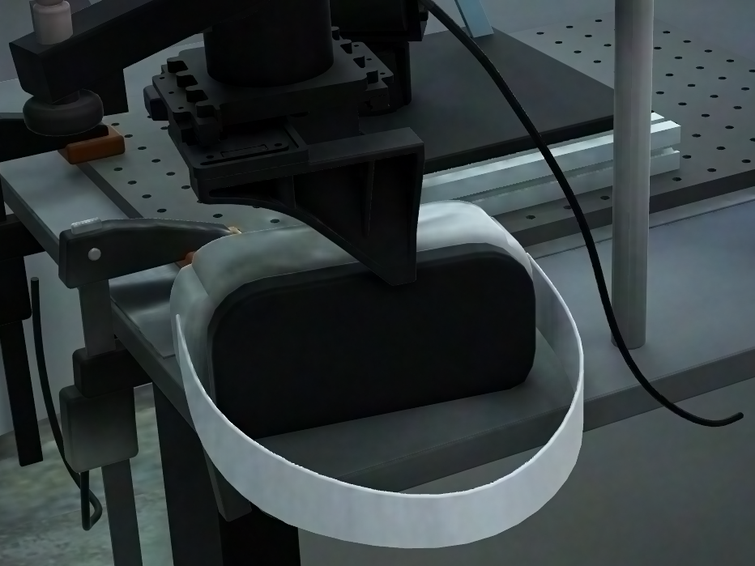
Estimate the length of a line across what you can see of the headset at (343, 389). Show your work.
Real span ≈ 19.0 cm
Endpoints: (191, 414), (583, 351)
Span in the image = sqrt((583 - 191)^2 + (414 - 351)^2) = 397 px
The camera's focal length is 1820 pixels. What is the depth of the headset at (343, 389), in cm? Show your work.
Distance = focal length * real span / span in the image = 1820 * 19.0 / 397 = 87.1 cm
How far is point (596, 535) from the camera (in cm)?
252.7
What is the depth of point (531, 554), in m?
2.494
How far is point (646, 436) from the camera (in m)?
2.755
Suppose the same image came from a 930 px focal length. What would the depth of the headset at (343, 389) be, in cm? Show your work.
Distance = focal length * real span / span in the image = 930 * 19.0 / 397 = 44.5 cm
